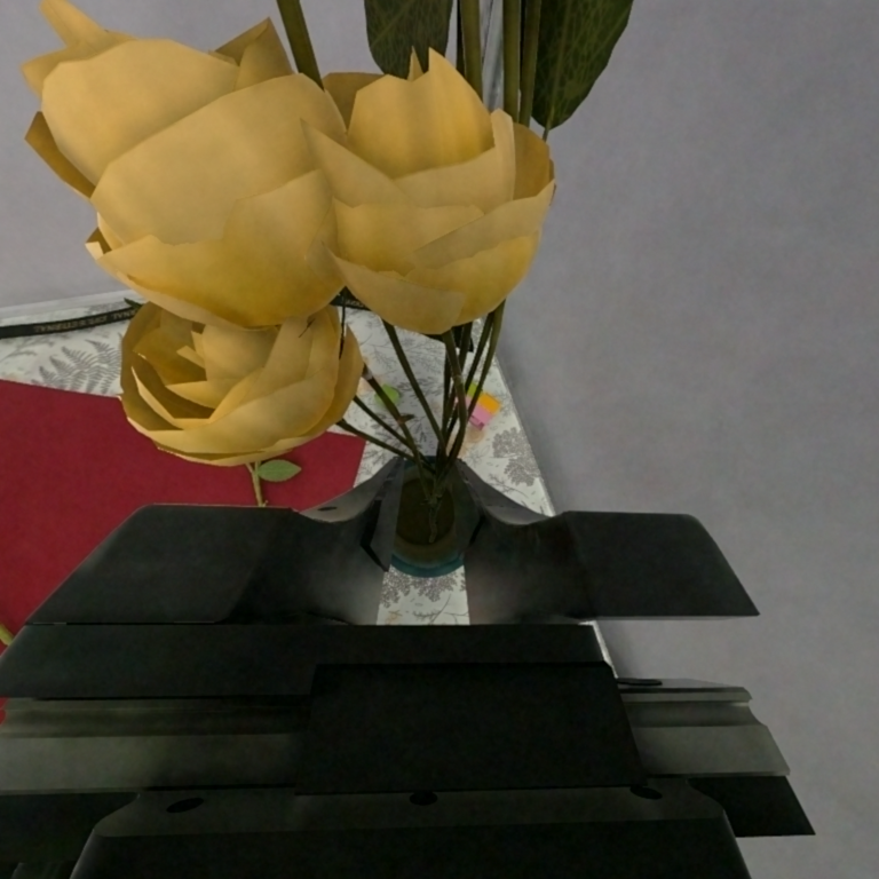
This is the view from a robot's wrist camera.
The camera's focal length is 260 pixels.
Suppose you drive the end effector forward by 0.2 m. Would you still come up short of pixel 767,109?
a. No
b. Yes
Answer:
a.
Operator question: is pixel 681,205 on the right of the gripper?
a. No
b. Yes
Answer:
b.
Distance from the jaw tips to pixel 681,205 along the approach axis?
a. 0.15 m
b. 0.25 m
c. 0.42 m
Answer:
a.
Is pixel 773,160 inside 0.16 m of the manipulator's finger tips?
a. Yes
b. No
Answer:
b.
